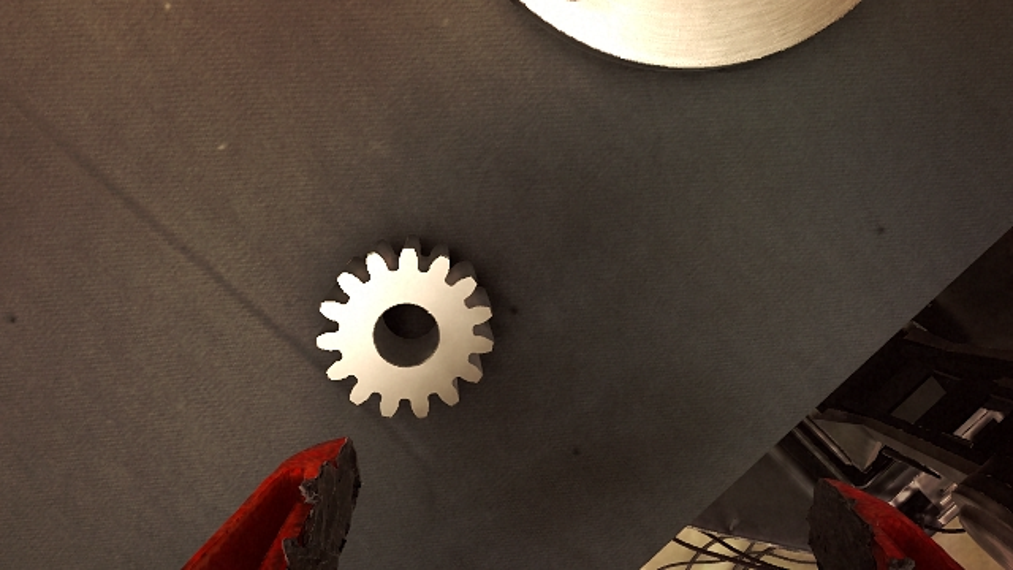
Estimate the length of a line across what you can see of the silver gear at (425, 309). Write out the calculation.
Actual size ≈ 4.0 cm
Opposite edges: (356, 379), (471, 264)
Size in the image = √((471 - 356)² + (379 - 264)²) = 163 px
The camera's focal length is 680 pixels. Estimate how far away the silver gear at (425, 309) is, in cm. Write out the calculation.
Depth = focal length × actual size / size in the image = 680 × 4.0 / 163 = 16.7 cm
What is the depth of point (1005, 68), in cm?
19.0
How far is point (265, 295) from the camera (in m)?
0.181
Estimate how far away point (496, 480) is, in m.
0.198
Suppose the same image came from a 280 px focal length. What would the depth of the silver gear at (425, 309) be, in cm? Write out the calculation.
Depth = focal length × actual size / size in the image = 280 × 4.0 / 163 = 6.9 cm
